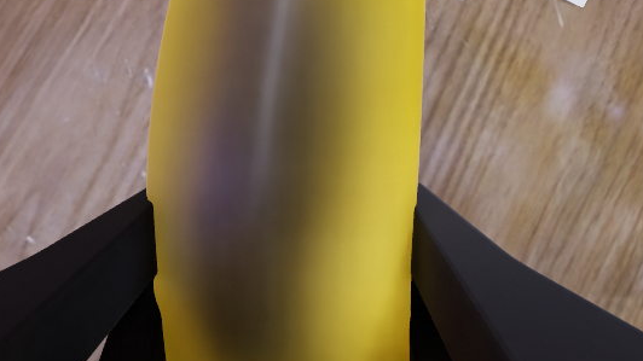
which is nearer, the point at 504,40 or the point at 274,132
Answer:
the point at 274,132
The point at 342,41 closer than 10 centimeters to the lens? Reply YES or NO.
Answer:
YES
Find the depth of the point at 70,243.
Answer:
7 centimeters
